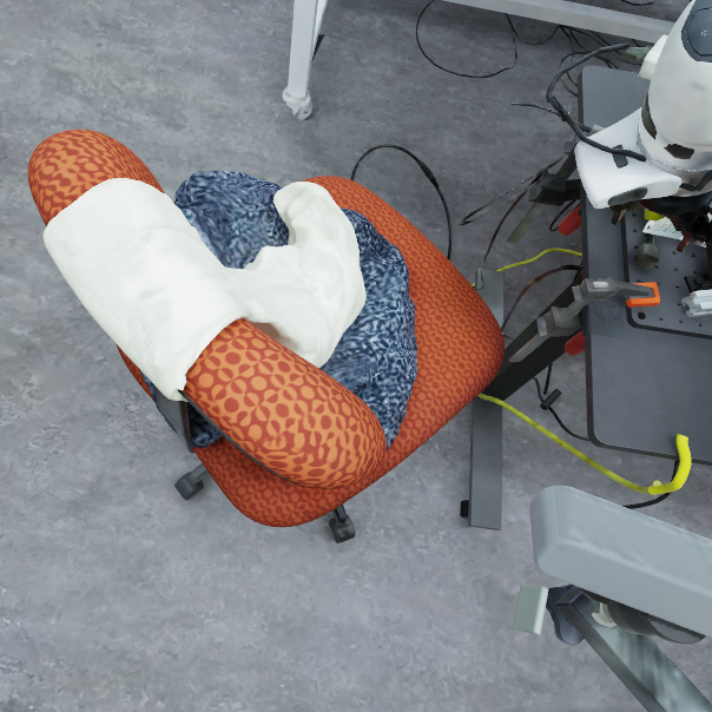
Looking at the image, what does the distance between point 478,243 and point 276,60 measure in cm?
83.7

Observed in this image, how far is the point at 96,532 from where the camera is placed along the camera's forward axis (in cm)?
130.9

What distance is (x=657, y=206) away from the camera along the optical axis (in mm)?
625

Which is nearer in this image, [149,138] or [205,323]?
[205,323]

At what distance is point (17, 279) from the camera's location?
58.68 inches

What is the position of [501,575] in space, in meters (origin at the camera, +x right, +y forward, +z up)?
(0.318, 1.433, -0.493)

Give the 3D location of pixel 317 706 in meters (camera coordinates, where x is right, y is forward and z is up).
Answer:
(-0.083, 1.268, -0.721)

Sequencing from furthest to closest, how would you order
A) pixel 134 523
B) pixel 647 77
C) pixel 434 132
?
1. pixel 434 132
2. pixel 134 523
3. pixel 647 77

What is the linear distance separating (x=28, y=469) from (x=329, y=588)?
72.8 cm

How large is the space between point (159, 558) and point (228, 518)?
0.560 ft

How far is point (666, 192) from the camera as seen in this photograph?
22.59 inches

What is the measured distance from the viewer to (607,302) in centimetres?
84.4

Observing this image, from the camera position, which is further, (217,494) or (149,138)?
(149,138)

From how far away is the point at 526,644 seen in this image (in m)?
1.39

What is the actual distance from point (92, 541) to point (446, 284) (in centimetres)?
92.6

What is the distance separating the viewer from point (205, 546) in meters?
1.34

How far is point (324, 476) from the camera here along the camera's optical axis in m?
0.53
